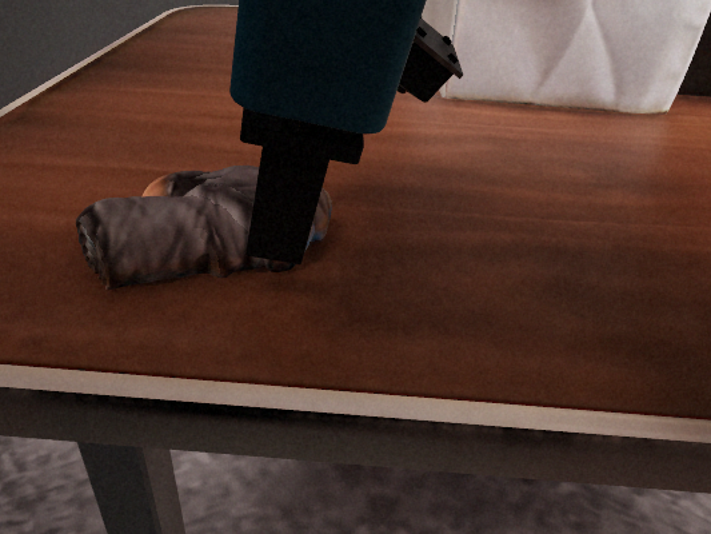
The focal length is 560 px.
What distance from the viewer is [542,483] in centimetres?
99.7

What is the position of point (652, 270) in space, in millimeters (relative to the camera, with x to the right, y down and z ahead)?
(149, 2, 284)

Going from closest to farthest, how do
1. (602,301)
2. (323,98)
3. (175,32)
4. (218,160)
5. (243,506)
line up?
1. (323,98)
2. (602,301)
3. (218,160)
4. (175,32)
5. (243,506)

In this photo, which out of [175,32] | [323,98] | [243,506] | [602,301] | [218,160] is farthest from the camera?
[243,506]

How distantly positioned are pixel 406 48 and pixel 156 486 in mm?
379

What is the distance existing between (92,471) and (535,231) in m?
0.336

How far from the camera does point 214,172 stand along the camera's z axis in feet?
0.880

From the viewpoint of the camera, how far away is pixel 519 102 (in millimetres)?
494

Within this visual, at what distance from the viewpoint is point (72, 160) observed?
34.6 cm

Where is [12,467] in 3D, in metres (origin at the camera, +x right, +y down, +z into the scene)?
(-0.590, 0.345, 0.939)

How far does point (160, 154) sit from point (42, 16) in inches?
30.38

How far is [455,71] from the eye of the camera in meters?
0.209

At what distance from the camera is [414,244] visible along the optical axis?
11.38 inches

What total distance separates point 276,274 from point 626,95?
0.377 m

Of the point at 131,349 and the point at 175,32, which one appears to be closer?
the point at 131,349

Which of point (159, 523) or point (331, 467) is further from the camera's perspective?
point (331, 467)

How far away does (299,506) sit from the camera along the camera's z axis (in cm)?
92.3

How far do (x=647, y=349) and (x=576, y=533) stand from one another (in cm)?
83.5

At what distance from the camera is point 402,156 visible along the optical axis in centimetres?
38.3

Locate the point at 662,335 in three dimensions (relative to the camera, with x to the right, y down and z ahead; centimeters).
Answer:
(13.0, 2.9, 24.1)

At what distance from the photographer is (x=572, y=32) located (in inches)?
17.68

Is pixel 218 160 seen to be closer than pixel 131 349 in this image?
No

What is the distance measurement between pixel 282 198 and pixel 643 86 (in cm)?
39.8
